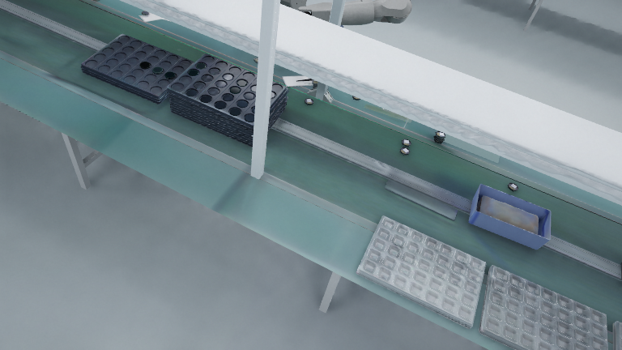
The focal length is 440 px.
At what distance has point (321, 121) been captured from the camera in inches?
78.16

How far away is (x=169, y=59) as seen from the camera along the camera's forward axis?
2.040m

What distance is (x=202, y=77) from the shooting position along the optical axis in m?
1.845

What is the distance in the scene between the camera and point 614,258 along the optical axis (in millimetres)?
1697

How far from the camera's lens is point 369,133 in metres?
1.982

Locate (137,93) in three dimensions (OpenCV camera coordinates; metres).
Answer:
(-0.759, -0.356, 1.908)

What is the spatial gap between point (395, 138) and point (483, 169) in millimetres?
409

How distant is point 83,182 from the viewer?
239.8 cm

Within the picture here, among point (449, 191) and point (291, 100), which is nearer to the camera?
point (449, 191)

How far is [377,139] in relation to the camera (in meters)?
1.959

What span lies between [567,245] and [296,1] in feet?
5.370

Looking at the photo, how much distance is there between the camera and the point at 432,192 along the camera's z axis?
69.84 inches

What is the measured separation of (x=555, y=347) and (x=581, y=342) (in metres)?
0.100

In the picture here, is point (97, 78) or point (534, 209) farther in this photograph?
point (97, 78)

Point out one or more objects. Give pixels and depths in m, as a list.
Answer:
- black tray [181,91]: 1.763 m
- clear tray [407,258]: 1.530 m
- metal rail [389,172]: 1.813 m
- blue parts bin [517,212]: 1.671 m
- white sheet [292,79]: 2.161 m

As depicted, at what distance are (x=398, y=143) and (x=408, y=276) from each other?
0.691 m

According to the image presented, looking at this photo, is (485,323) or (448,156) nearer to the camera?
(485,323)

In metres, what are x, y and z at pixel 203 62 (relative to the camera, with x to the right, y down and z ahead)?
(-0.467, -0.488, 1.901)
